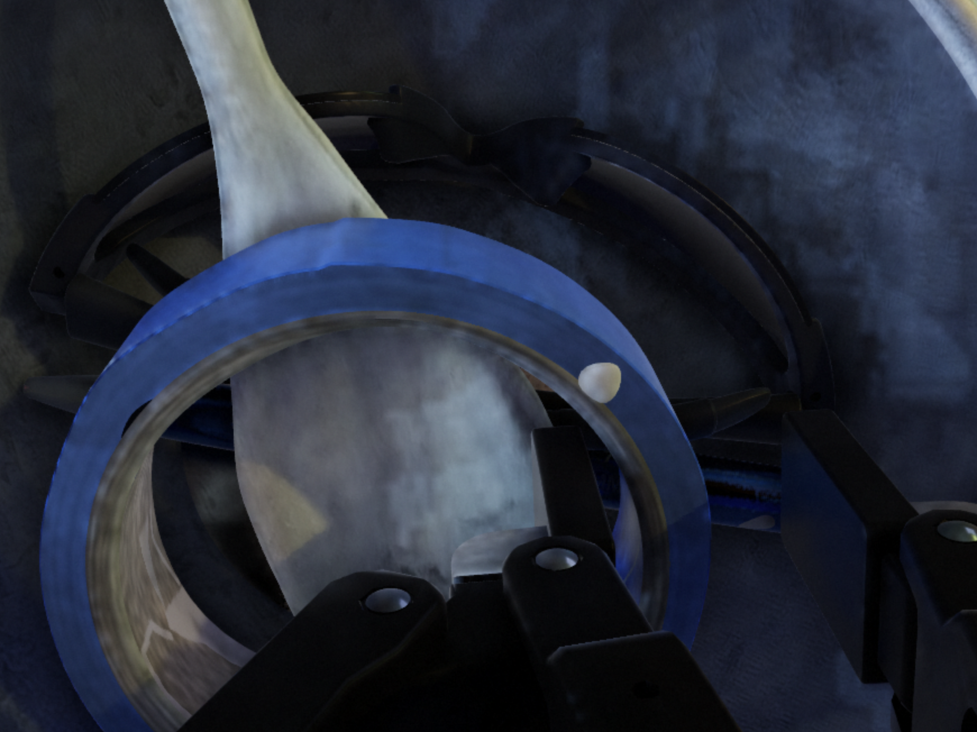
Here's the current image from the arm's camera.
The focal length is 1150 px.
Question: How much reach is still needed along the approach axis to get level with pixel (416, 534) in cm? Just the number.
Answer: 1.6

Question: Sideways, where's pixel (416, 534) compared to the fingertips in cm? Just the number. Positive means right.
Answer: -4.0

